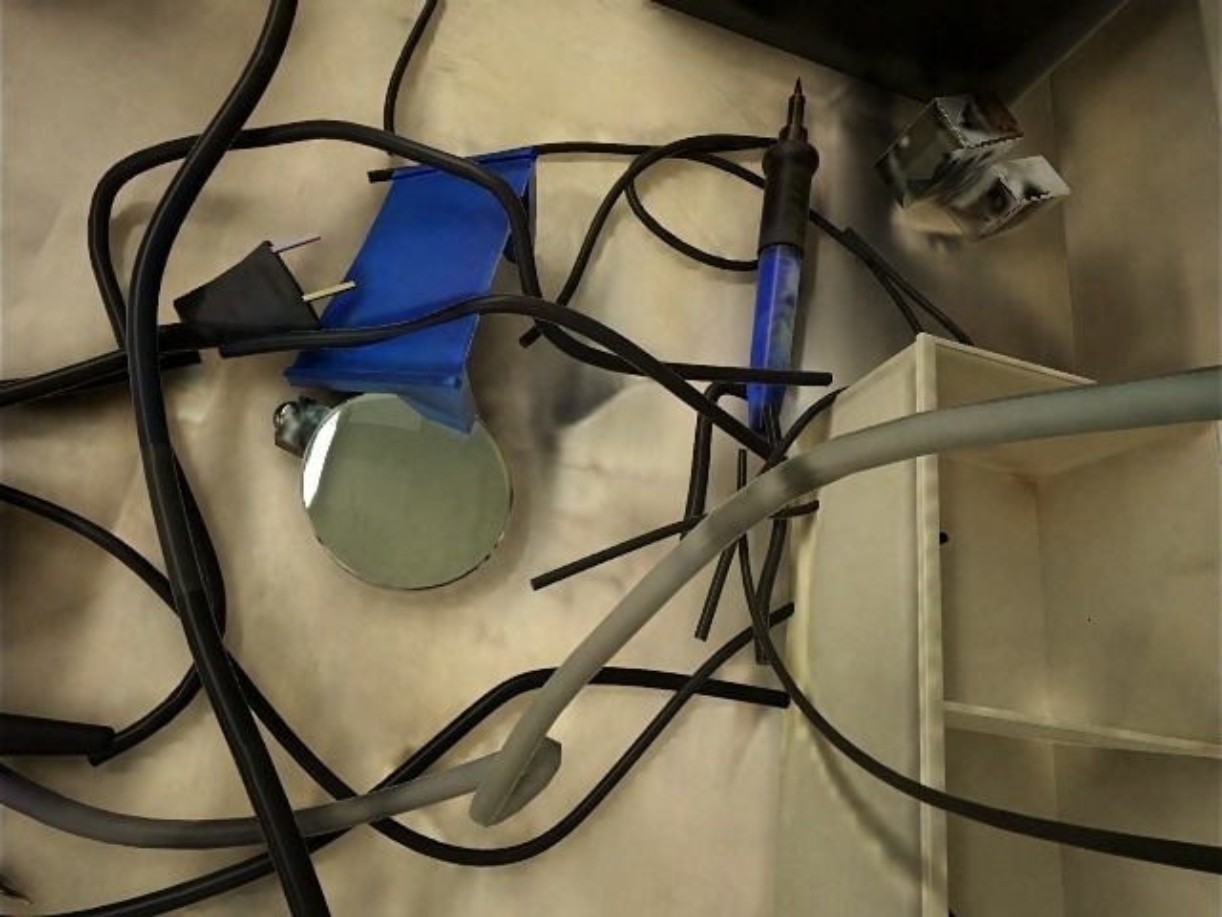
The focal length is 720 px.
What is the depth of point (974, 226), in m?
0.313
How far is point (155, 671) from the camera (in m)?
0.192
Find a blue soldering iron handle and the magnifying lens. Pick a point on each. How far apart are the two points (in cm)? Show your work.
Blue soldering iron handle: at (772, 323), depth ≈ 26.0 cm
Magnifying lens: at (394, 497), depth ≈ 21.0 cm
Offset across the image ≈ 13.6 cm
Depth offset = 26.0 - 21.0 = 5.0 cm
Straight-line distance = √(offset across the image² + depth offset²) = √(13.6² + 5.0²) = 14.5 cm
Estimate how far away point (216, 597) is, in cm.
19.5
